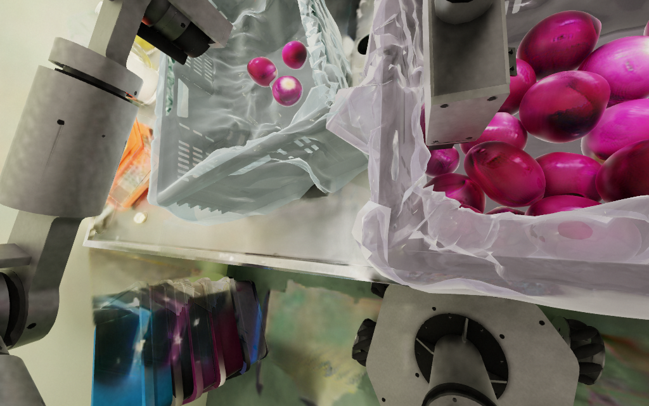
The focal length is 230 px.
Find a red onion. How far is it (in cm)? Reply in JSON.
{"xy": [552, 115], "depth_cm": 27.7}
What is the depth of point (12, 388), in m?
0.149
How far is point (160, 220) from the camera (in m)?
0.800
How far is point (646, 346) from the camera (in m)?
0.757
